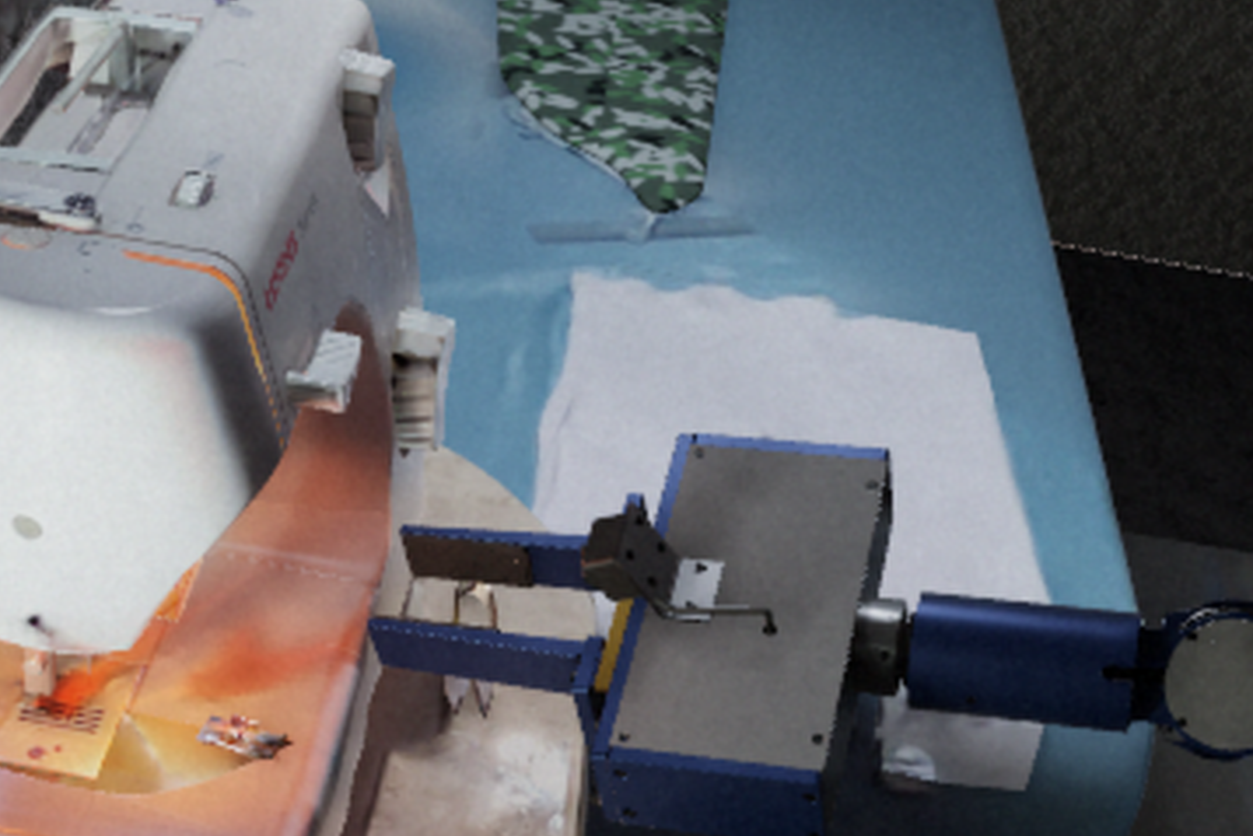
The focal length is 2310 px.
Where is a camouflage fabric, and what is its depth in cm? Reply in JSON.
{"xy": [575, 19], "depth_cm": 210.7}
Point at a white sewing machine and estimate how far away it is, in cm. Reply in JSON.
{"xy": [57, 351], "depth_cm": 72.2}
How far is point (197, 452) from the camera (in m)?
0.76
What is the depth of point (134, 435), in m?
0.74
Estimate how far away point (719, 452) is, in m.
0.89
